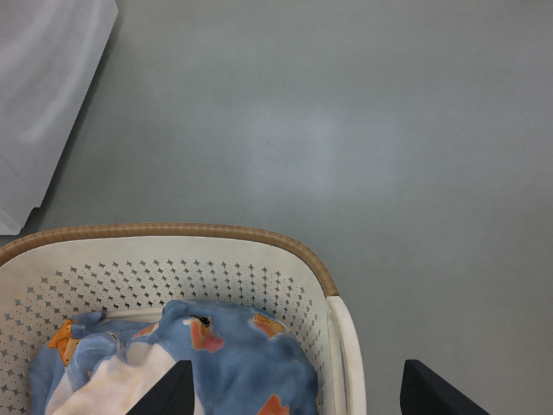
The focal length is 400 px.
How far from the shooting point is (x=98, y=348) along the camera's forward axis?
32.9 centimetres

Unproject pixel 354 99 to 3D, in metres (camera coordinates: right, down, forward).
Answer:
(0.124, -0.174, 0.628)

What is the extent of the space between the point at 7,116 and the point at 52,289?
0.20m

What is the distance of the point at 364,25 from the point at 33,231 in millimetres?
645

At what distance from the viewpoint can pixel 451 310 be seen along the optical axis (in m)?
0.45

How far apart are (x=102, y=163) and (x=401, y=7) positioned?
62.8 centimetres

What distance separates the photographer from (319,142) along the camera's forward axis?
0.58 metres

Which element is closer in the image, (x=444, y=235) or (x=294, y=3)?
(x=444, y=235)

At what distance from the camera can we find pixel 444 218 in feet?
1.68

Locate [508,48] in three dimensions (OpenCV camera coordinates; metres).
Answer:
(0.412, -0.284, 0.698)

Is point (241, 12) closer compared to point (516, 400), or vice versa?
point (516, 400)

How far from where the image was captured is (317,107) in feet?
2.03

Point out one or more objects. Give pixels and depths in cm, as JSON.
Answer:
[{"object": "blue clothes", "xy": [249, 363], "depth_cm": 31.1}]

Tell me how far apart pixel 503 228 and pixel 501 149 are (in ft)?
0.45

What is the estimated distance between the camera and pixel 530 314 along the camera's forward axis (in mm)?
446

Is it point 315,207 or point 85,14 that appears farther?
point 85,14

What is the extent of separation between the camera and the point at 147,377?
11.92 inches

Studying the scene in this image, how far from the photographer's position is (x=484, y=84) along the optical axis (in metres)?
0.65
